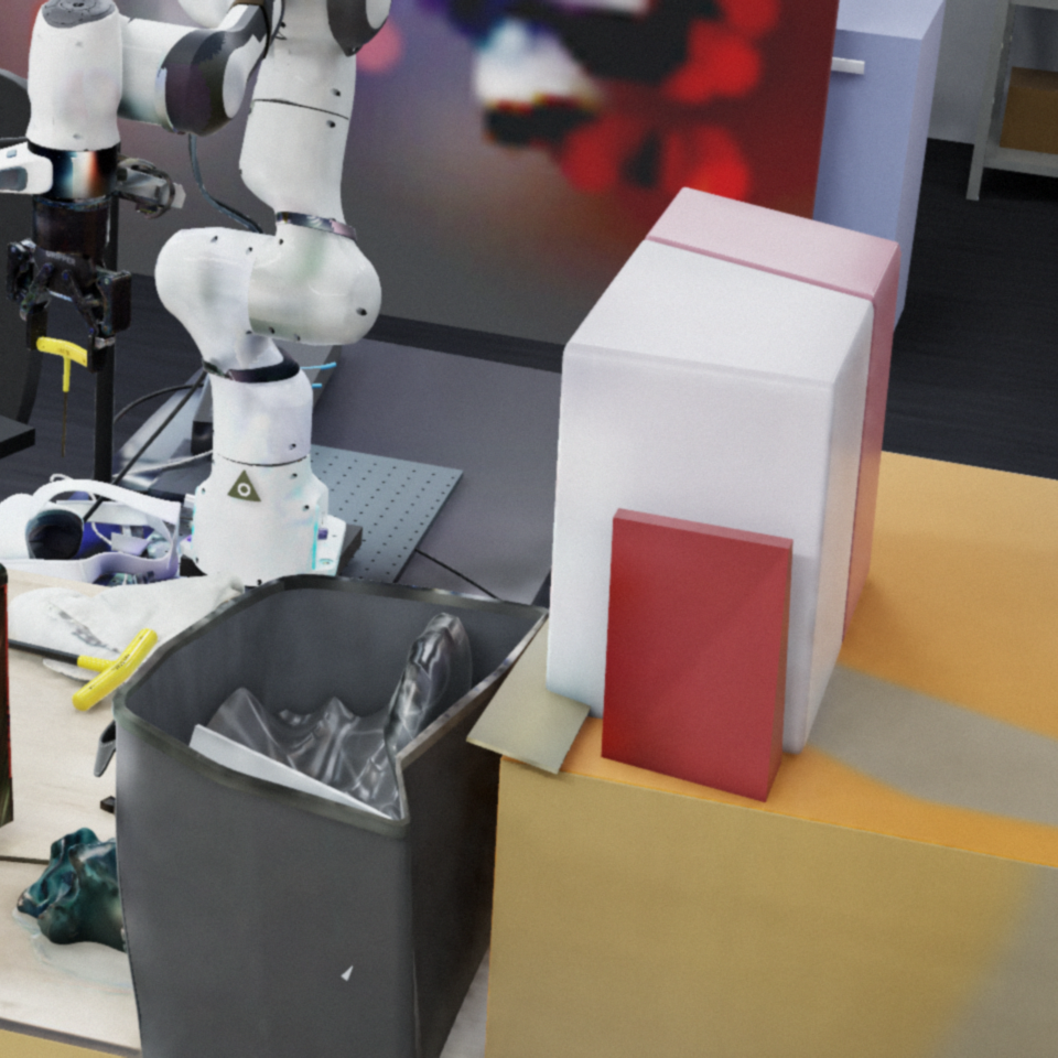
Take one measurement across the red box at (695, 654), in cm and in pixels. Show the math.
Actual size ≈ 13.2 cm
Opposite edges: (606, 650), (786, 660)
Size in the image = √((786 − 606)² + (660 − 650)²) = 180 px
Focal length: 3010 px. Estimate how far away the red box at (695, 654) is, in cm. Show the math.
Distance from the camera = focal length × actual size ÷ size in the image = 3010 × 13.2 ÷ 180 = 220.7 cm
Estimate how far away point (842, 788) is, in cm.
221.0
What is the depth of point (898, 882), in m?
2.162
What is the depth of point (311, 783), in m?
2.234
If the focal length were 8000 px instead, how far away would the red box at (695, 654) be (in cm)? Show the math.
Distance from the camera = focal length × actual size ÷ size in the image = 8000 × 13.2 ÷ 180 = 586.7 cm
